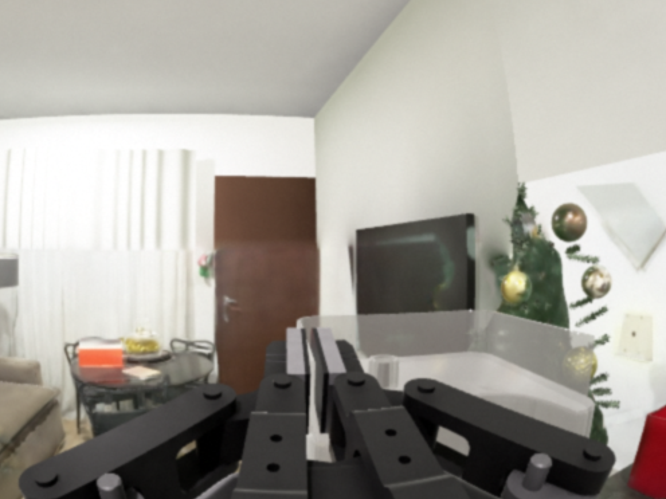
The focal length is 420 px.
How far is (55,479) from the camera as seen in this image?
59 mm

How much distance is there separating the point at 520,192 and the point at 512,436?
0.729 m

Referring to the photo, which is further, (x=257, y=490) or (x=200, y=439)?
(x=200, y=439)

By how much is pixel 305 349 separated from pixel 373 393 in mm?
34

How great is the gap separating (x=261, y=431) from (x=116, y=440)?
0.105ft

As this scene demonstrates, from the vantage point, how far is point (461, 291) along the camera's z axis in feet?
4.924

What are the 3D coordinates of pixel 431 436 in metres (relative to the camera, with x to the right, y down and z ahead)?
(0.028, 0.051, 0.105)

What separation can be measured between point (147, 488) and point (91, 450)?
0.015 metres

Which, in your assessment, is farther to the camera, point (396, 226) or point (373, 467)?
point (396, 226)

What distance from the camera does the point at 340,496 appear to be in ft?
0.227

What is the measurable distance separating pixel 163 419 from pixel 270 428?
27 mm

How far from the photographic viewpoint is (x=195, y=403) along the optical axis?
3.74 inches

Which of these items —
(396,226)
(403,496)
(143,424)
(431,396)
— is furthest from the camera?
(396,226)

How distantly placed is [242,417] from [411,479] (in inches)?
1.93

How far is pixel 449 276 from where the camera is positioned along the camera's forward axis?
1.583 metres

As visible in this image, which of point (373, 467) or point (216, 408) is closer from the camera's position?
point (373, 467)

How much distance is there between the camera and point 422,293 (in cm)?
179.1

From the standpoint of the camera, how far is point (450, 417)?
9.5cm

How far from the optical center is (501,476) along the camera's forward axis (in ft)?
0.279

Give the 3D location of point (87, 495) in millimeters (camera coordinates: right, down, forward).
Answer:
(-45, 49, 61)

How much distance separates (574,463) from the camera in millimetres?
72

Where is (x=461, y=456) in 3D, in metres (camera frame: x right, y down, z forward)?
(0.037, 0.058, 0.105)

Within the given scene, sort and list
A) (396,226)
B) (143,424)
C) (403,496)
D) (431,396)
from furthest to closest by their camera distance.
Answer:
(396,226), (431,396), (143,424), (403,496)
